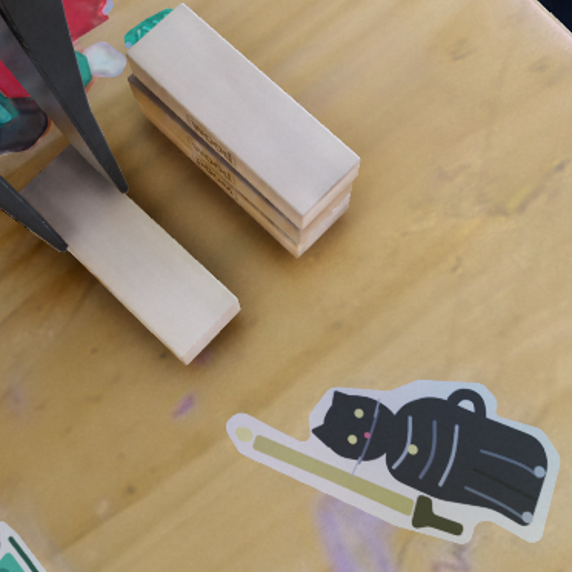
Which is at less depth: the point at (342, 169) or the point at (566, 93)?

That's the point at (342, 169).

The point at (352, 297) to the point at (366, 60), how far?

approx 0.084m

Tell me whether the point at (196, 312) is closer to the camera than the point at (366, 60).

Yep.

